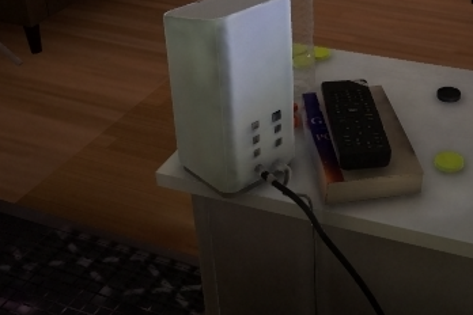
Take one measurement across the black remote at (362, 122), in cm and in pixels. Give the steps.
True size ≈ 6.0 cm
Edge pixels: (331, 130), (380, 118)
Size in pixels = √((380 - 331)² + (130 - 118)²) = 50 px
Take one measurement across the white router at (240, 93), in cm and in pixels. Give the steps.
True size ≈ 13.1 cm
Edge pixels: (171, 96), (293, 91)
Size in pixels = √((293 - 171)² + (96 - 91)²) = 122 px
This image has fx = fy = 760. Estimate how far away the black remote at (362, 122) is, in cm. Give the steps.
Distance from the camera = focal length · true size / size in pixels = 760 · 6.0 / 50 = 91.2 cm
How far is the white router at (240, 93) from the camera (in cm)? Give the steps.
Distance from the camera = focal length · true size / size in pixels = 760 · 13.1 / 122 = 81.6 cm
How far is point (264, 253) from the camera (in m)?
0.869
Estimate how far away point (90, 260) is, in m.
1.619
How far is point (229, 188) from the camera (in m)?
0.804
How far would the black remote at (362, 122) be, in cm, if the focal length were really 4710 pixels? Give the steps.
Distance from the camera = focal length · true size / size in pixels = 4710 · 6.0 / 50 = 565.2 cm
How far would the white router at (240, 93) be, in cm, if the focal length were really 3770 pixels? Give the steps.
Distance from the camera = focal length · true size / size in pixels = 3770 · 13.1 / 122 = 404.8 cm
